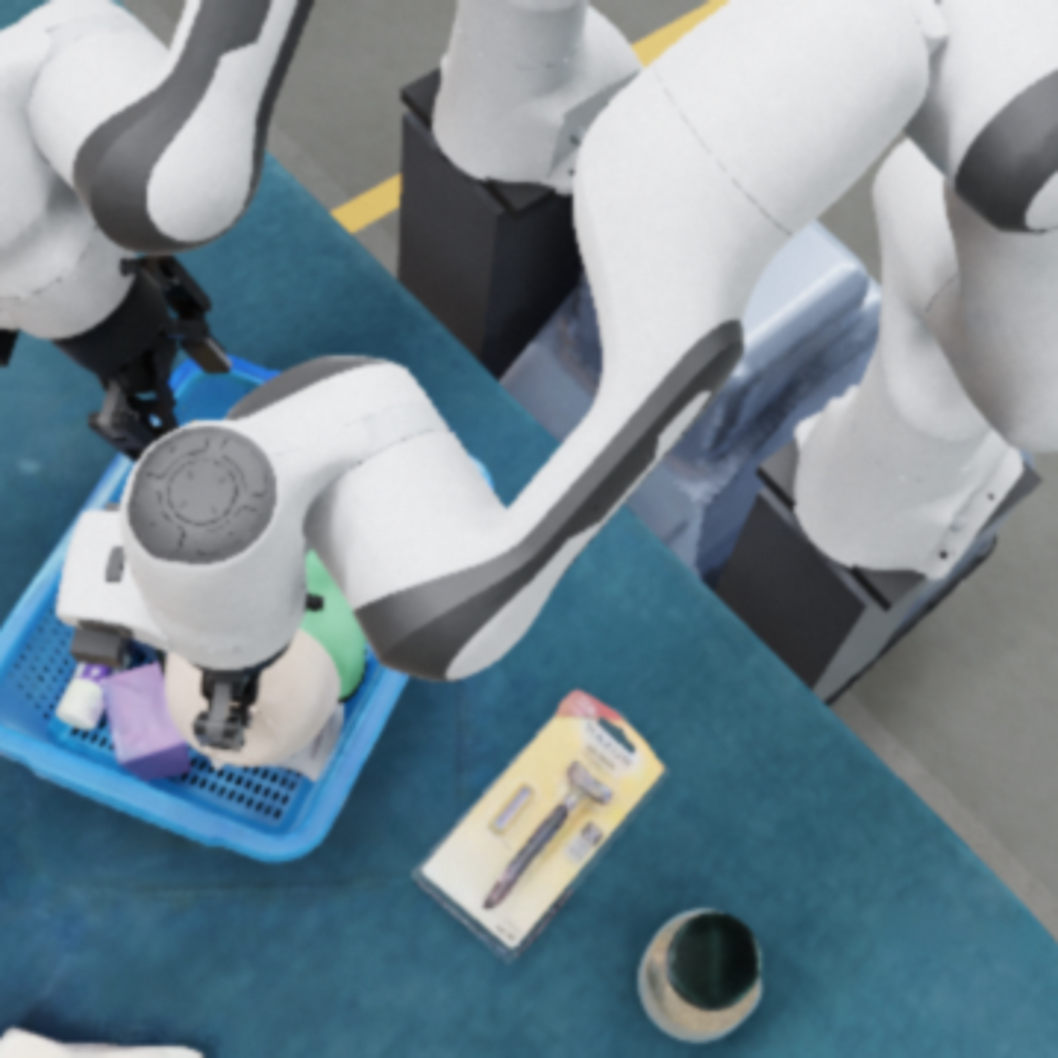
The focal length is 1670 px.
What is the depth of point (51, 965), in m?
1.179
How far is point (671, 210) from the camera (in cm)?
79.4
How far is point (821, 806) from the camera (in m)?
1.353
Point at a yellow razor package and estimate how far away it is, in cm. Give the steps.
Location: (580, 818)
Endpoints: (458, 921), (631, 725)
Apparent size = √((631 − 458)² + (921 − 725)²) = 261 px
True size ≈ 20.4 cm
Distance from the camera = focal length × true size ÷ apparent size = 1670 × 20.4 ÷ 261 = 130.5 cm
